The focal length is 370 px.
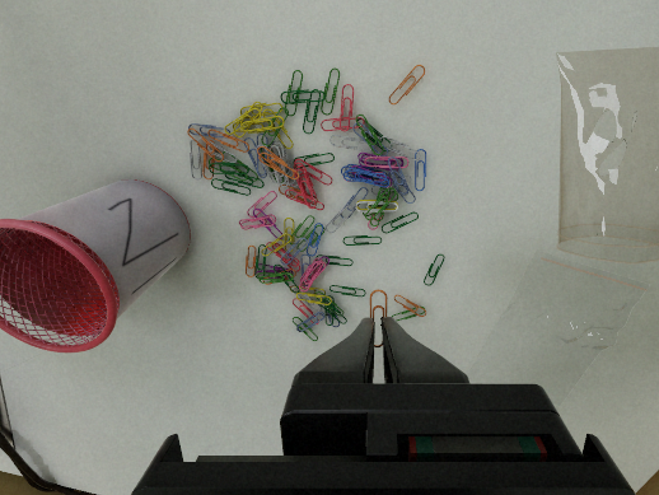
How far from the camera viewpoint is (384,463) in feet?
0.26

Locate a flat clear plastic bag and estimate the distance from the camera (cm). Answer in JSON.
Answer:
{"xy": [554, 332], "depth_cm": 29.3}

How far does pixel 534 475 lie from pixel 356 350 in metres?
0.06

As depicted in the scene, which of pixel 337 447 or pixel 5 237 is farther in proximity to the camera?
pixel 5 237

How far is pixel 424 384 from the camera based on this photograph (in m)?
0.10

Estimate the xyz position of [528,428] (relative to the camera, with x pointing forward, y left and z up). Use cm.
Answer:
(8.1, -4.6, -4.0)

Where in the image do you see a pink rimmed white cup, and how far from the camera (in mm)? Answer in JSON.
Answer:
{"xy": [129, 236], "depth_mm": 262}

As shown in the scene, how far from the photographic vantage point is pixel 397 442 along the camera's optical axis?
0.09 metres

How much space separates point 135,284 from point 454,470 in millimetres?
243

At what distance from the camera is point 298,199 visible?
0.29 meters

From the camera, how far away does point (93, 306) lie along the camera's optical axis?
30.0cm

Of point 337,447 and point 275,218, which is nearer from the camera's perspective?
point 337,447

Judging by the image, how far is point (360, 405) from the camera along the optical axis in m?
0.09

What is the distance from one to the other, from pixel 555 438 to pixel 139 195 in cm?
29.2

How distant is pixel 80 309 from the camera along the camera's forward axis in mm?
296

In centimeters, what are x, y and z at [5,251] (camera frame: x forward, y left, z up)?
(26.8, 20.4, 0.0)

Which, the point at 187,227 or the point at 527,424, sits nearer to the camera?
the point at 527,424

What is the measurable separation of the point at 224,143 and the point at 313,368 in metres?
0.21

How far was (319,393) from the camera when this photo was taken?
0.318 ft

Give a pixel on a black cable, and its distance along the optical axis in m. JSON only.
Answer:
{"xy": [1, 439], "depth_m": 0.493}
